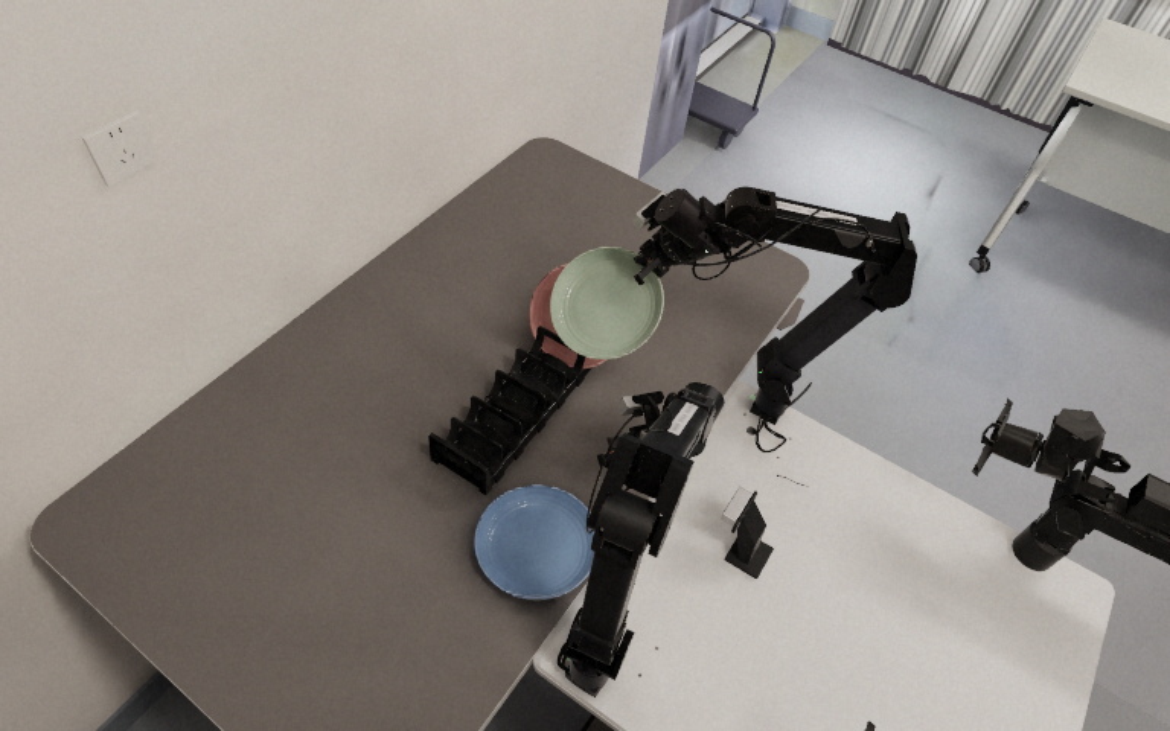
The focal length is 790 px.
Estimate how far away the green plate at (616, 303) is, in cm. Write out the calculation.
Real size: about 19.5 cm
Edge pixels: (567, 265), (645, 342)
Size in the image = sqrt((645 - 567)^2 + (342 - 265)^2) = 110 px
Distance = focal length * real size / size in the image = 790 * 19.5 / 110 = 140.0 cm
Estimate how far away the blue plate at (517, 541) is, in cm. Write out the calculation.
Real size: about 19.2 cm
Edge pixels: (533, 484), (533, 599)
Size in the image = 599 - 484 = 115 px
Distance = focal length * real size / size in the image = 790 * 19.2 / 115 = 131.9 cm
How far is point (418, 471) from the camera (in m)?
1.35
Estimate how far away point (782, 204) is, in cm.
114.7
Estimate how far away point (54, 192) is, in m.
1.01
